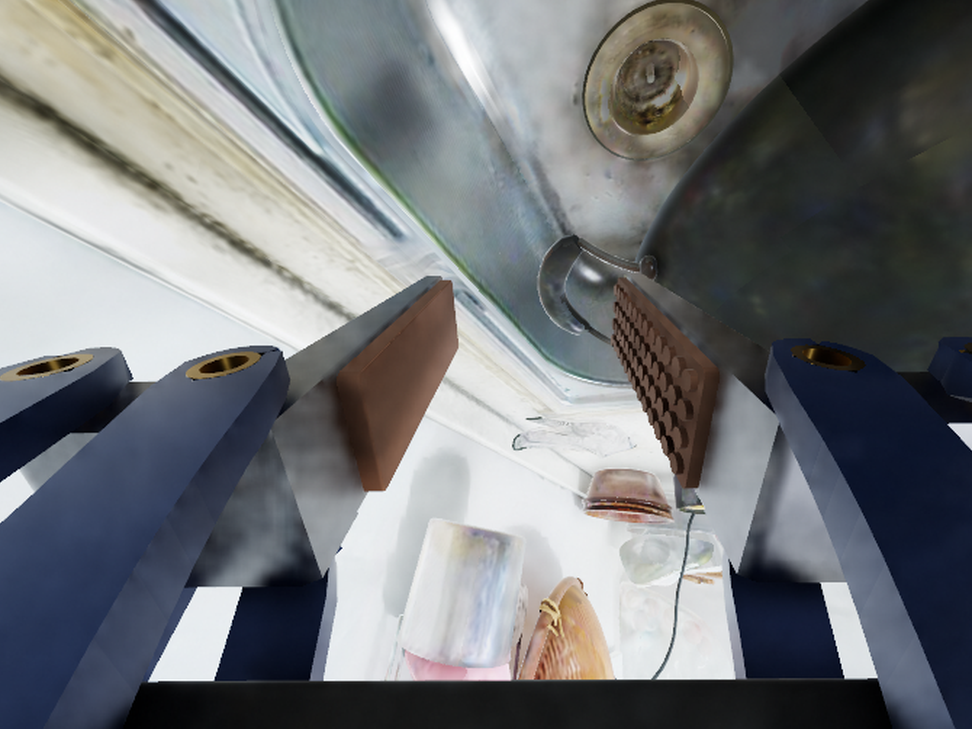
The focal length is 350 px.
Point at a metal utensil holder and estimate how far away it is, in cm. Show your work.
Location: (472, 619)
Edge pixels: (409, 597), (514, 620)
Span in the image = √((514 − 409)² + (620 − 597)²) = 107 px
Physical span ≈ 8.8 cm
Depth = focal length × physical span ÷ span in the image = 350 × 8.8 ÷ 107 = 28.8 cm
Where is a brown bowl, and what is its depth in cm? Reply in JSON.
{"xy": [643, 517], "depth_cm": 70.6}
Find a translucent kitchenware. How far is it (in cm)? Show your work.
Location: (656, 564)
Edge pixels: (645, 529), (667, 578)
Span in the image = √((667 − 645)² + (578 − 529)²) = 54 px
Physical span ≈ 10.9 cm
Depth = focal length × physical span ÷ span in the image = 350 × 10.9 ÷ 54 = 70.6 cm
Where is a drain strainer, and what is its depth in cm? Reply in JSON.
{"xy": [659, 84], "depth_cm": 30.6}
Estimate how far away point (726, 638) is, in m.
0.794
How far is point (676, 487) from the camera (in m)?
0.634
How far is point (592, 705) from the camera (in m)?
0.015
